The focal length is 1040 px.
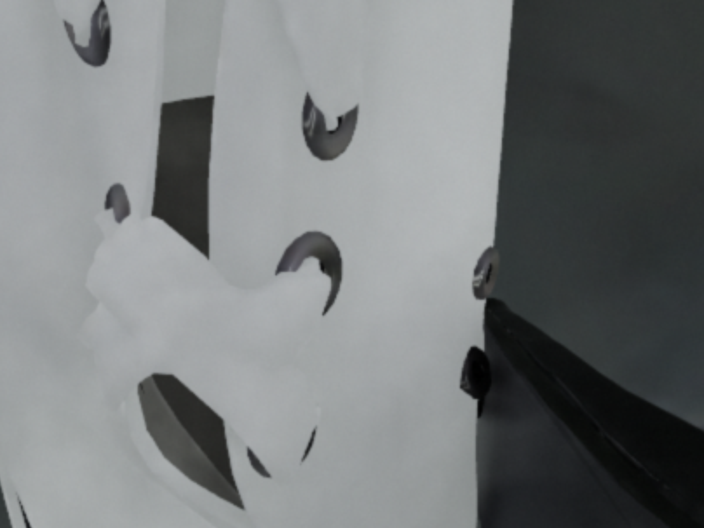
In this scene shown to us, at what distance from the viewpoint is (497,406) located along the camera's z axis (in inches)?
5.07

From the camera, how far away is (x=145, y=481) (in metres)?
0.135

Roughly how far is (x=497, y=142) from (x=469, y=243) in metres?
0.012

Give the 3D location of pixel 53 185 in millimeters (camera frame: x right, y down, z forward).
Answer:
(-32, -8, 110)

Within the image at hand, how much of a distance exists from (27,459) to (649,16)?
0.176 meters

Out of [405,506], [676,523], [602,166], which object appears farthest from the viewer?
[602,166]

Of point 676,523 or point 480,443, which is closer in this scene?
point 676,523

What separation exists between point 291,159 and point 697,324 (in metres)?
0.237

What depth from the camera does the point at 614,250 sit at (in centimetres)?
28.2

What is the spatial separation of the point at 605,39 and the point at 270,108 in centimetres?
16.5

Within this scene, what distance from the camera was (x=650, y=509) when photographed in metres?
0.082

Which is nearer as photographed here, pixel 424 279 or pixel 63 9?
pixel 63 9

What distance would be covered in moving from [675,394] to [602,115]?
0.110 m

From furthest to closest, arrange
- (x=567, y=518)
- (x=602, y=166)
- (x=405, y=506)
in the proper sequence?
1. (x=602, y=166)
2. (x=405, y=506)
3. (x=567, y=518)

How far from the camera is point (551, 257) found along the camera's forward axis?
0.277m

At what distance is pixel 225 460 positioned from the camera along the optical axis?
0.535ft

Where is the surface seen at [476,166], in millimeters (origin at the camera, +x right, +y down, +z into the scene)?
(14, -11, 119)

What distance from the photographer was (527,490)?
11.6cm

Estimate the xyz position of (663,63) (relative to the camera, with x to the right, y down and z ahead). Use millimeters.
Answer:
(73, -47, 251)

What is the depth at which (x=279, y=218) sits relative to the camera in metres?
0.099

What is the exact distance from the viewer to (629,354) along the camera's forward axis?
12.14 inches

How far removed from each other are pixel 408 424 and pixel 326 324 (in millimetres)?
20
